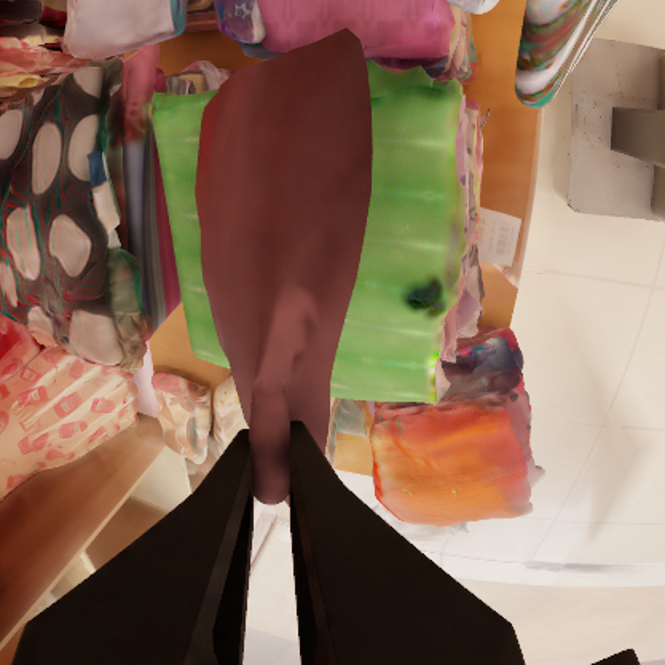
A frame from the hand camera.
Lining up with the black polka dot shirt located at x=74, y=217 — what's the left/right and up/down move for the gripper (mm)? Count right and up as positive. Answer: -130, 11
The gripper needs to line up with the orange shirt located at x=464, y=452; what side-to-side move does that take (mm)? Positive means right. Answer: 198
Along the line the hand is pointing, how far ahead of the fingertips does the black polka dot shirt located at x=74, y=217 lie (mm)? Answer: 179
